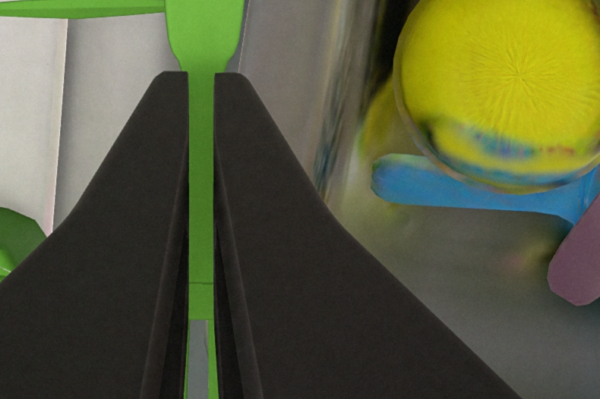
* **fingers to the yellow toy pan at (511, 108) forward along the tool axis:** 0.051 meters.
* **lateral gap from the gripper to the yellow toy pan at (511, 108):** 0.052 meters right.
